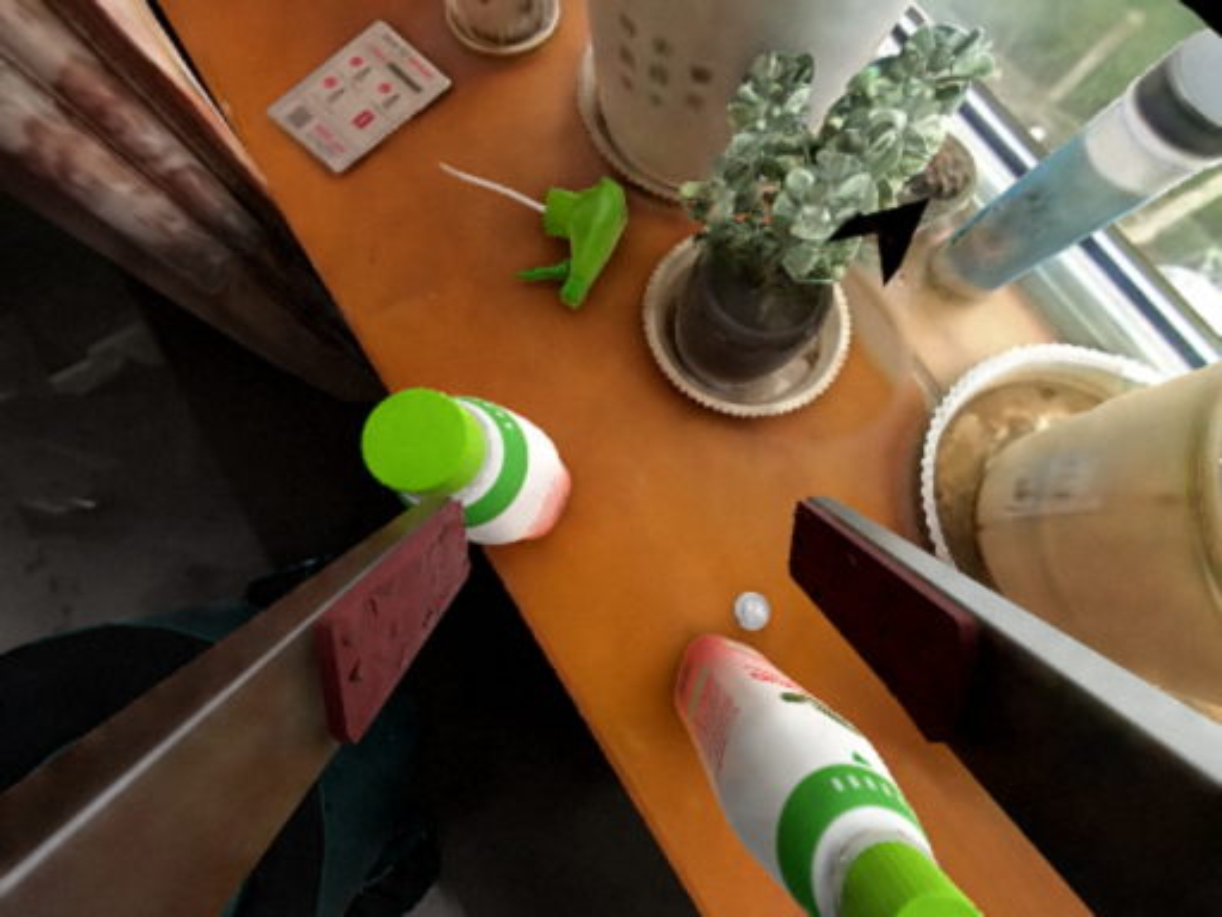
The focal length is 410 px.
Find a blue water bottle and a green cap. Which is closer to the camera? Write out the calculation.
Blue water bottle: pixel (984, 247), depth ≈ 29.9 cm
Green cap: pixel (449, 447), depth ≈ 11.5 cm
Compare the depths: 11.5 < 29.9
Closer to the camera: green cap
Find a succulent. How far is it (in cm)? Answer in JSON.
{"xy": [786, 275], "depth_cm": 28.6}
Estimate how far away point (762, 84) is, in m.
0.22
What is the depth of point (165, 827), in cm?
2.9
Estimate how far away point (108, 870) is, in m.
0.03
